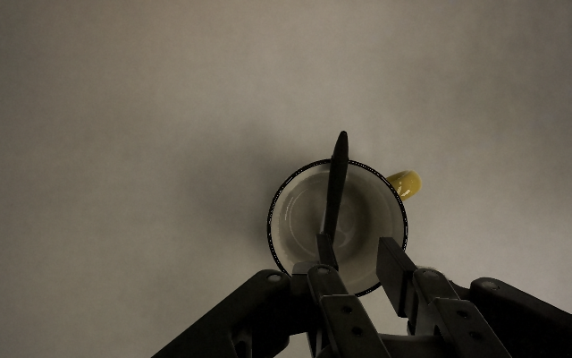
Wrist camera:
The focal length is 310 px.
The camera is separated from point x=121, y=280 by 30.0 centimeters.
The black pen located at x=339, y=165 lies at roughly 20.4 centimeters from the camera.
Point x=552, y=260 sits 29.7 centimeters from the camera.
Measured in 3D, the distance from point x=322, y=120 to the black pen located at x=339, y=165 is 11.3 centimeters.
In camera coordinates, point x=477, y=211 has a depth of 30.0 centimeters.
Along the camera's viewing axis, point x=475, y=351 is 7.5 centimeters out.
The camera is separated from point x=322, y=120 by 30.6 centimeters.
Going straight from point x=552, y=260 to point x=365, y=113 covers 22.5 centimeters.
